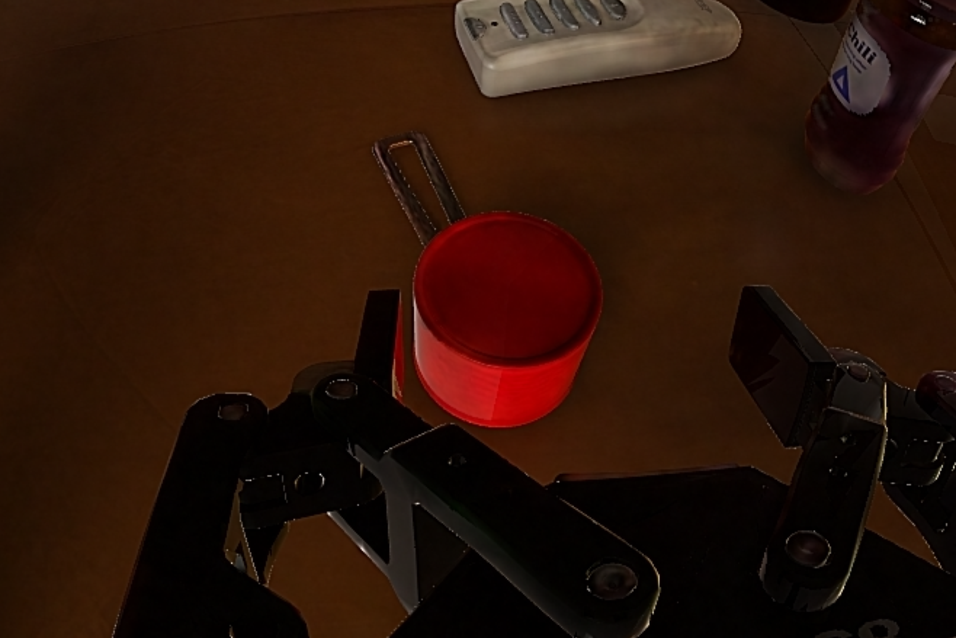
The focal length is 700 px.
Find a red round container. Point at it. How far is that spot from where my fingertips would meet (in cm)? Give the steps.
Where the fingertips would meet: at (566, 306), depth ≈ 17.1 cm
Red round container: at (517, 339), depth ≈ 17.2 cm
Ahead = object depth - fingertip depth = 17.2 - 17.1 = 0.1 cm
Right of the fingertips ≈ -1.2 cm
Down from the fingertips ≈ 0.8 cm
Total distance = √(ahead² + right² + down²) = √(0.1² + (-1.2)² + 0.8²) = 1.4 cm
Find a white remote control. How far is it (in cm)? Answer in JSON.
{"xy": [525, 19], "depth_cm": 27.0}
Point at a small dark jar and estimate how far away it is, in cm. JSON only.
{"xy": [849, 146], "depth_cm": 23.7}
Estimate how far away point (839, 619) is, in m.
0.071
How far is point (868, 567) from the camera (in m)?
0.079
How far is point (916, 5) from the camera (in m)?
0.179
